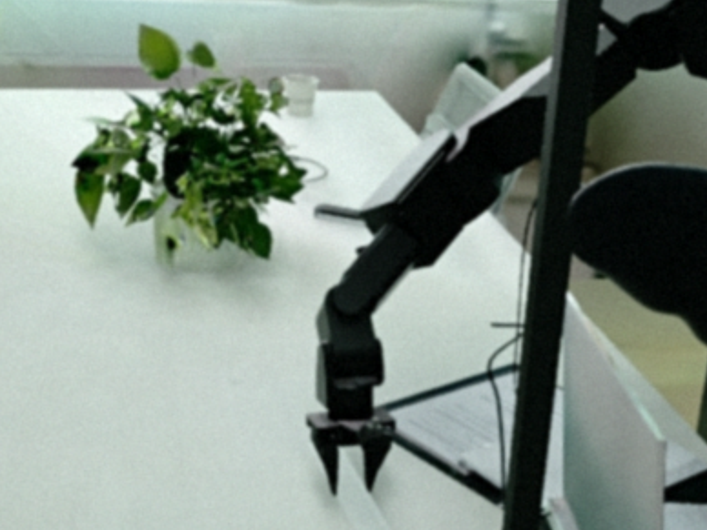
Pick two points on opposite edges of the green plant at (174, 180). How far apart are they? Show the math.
True size ≈ 37.6 cm
Edges: (75, 193), (295, 165)
Apparent size = √((295 − 75)² + (193 − 165)²) = 222 px
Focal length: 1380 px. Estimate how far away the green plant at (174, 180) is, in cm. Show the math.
Distance = focal length × true size ÷ apparent size = 1380 × 37.6 ÷ 222 = 233.7 cm
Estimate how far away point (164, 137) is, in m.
2.222
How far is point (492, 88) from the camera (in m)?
3.097
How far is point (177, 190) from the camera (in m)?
2.312
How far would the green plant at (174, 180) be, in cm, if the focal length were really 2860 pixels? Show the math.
Distance = focal length × true size ÷ apparent size = 2860 × 37.6 ÷ 222 = 484.4 cm
